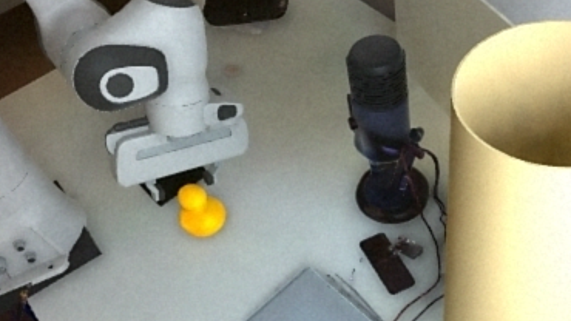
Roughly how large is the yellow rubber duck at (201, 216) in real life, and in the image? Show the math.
Physical span ≈ 7.3 cm
Opposite edges: (201, 188), (201, 236)
Span in the image = 236 - 188 = 48 px
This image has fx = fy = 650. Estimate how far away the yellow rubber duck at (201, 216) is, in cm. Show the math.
Depth = focal length * physical span / span in the image = 650 * 7.3 / 48 = 98.9 cm
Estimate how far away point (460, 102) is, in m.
0.469
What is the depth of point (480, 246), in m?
0.477
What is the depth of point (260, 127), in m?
1.122
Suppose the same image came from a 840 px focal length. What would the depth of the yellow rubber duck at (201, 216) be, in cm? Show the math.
Depth = focal length * physical span / span in the image = 840 * 7.3 / 48 = 127.8 cm
